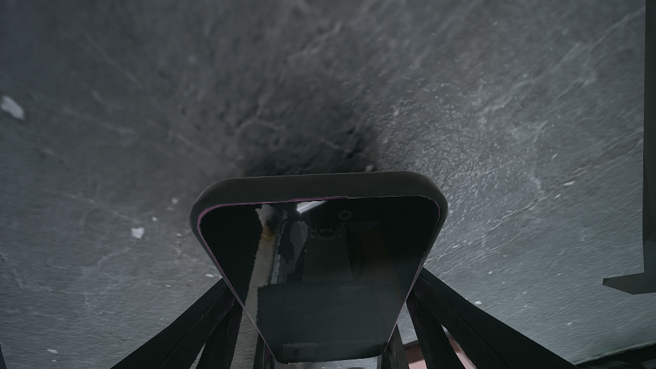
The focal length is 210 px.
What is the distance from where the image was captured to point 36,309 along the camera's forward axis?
110 mm

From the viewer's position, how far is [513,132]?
8.0 centimetres

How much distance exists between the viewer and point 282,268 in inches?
2.84

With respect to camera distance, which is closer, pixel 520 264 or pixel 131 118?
pixel 131 118

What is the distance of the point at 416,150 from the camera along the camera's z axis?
8.0cm

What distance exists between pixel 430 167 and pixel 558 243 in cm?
10.9

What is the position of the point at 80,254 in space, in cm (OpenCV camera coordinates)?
(-11.0, 3.1, 9.3)

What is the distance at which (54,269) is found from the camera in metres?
0.10

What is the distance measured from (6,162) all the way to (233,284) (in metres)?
0.08

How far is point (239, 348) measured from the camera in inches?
6.27

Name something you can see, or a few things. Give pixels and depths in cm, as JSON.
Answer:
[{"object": "black phone case", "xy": [340, 182], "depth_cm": 5.5}]

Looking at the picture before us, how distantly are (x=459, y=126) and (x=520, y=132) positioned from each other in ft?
0.09

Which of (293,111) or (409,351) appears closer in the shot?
(293,111)

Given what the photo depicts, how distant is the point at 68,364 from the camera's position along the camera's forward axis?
0.15 meters

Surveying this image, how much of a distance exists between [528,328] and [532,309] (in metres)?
0.04

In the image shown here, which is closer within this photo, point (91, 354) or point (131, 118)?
point (131, 118)

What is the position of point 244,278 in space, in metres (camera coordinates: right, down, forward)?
(-0.030, 0.034, 0.074)

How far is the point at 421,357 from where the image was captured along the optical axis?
0.18 metres
